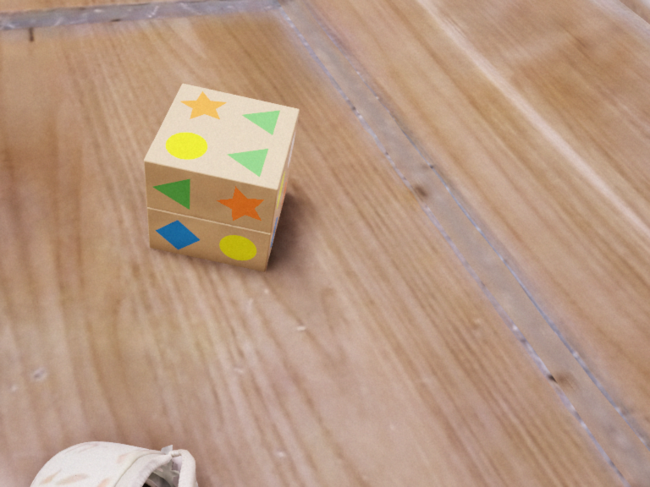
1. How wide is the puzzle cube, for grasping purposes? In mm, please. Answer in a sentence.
The width across the puzzle cube works out to 56 mm.
